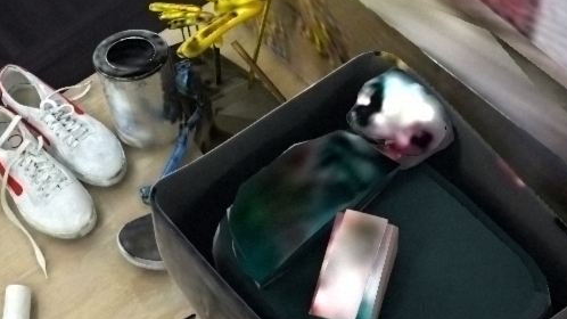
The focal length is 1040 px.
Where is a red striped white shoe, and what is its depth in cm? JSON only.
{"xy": [38, 195], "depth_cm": 140.7}
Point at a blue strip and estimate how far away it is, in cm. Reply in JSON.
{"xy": [182, 131], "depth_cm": 144.5}
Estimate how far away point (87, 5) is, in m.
2.830
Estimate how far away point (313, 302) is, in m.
0.990
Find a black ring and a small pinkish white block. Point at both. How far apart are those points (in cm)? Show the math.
Black ring: at (118, 64), depth ≈ 136.5 cm
Small pinkish white block: at (353, 266), depth ≈ 97.8 cm
Difference across the image ≈ 35.9 cm
Depth difference = 136.5 - 97.8 = 38.7 cm
Total distance = sqrt(difference across the image^2 + depth difference^2) = sqrt(35.9^2 + 38.7^2) = 52.8 cm
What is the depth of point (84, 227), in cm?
138.8
